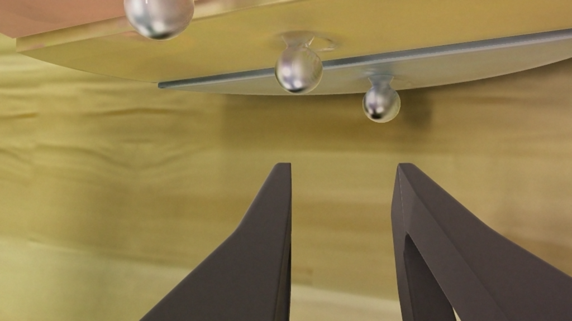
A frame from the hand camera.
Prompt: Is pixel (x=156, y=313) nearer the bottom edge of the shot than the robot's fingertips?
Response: yes

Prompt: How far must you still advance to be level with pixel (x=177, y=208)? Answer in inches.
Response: 8.0

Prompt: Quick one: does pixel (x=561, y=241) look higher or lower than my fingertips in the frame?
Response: lower

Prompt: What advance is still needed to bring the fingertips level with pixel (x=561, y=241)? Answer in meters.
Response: 0.110

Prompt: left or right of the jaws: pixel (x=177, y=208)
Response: left

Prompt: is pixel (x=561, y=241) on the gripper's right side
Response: yes

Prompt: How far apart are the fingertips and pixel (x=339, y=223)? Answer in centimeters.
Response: 22.9

